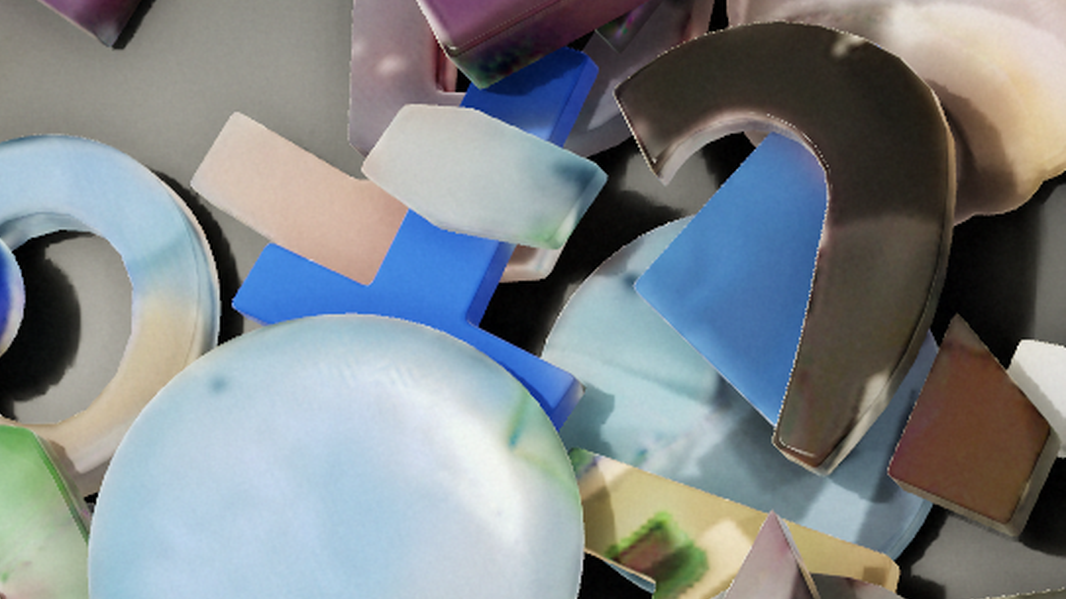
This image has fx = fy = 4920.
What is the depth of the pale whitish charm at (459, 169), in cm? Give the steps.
Actual size ~ 2.5 cm
Edges: (382, 135), (578, 222)
Size in the image = sqrt((578 - 382)**2 + (222 - 135)**2) = 214 px
Distance = focal length * actual size / size in the image = 4920 * 2.5 / 214 = 57.5 cm
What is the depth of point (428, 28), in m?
0.587
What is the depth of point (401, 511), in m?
0.555
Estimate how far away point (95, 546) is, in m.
0.565
